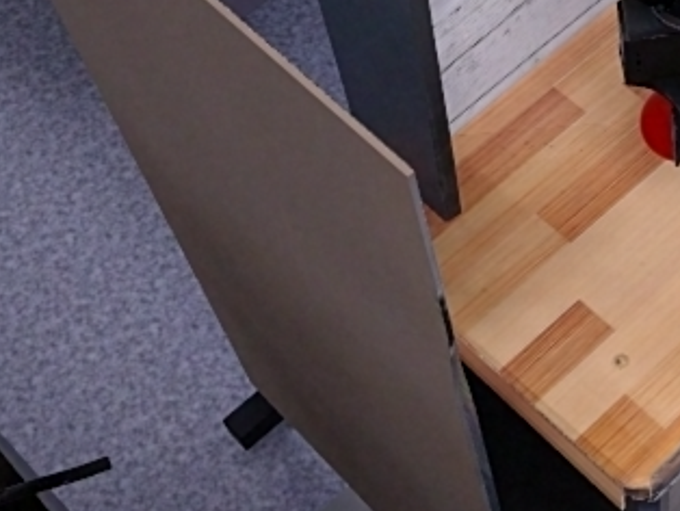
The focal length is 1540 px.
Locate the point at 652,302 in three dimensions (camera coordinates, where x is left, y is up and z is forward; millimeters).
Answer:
(-181, -27, 884)

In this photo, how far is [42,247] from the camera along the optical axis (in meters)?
1.72

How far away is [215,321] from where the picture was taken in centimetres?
163.5

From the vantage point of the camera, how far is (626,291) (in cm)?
89.0

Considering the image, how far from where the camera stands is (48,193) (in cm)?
175.9

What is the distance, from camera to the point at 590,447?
846 millimetres

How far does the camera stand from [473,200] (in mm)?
941

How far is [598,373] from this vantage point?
34.15 inches

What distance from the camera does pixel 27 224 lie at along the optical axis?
1.74 metres

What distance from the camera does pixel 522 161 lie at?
94.9 centimetres

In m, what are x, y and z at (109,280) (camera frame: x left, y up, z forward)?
(0.246, -0.026, 1.685)

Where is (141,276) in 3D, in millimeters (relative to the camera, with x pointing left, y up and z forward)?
(211, -21, 1680)
